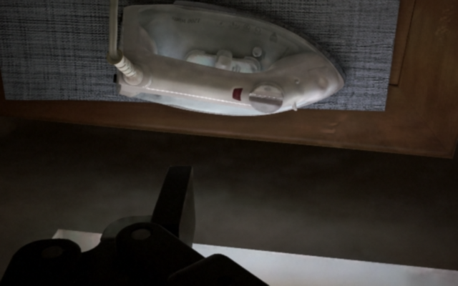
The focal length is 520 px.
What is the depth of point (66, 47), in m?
0.591
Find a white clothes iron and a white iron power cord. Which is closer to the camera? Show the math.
White clothes iron: pixel (167, 38), depth ~ 52.8 cm
White iron power cord: pixel (113, 26), depth ~ 41.5 cm
Compare the depths: 41.5 < 52.8
Closer to the camera: white iron power cord
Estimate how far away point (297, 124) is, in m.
0.613
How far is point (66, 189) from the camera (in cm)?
63.3
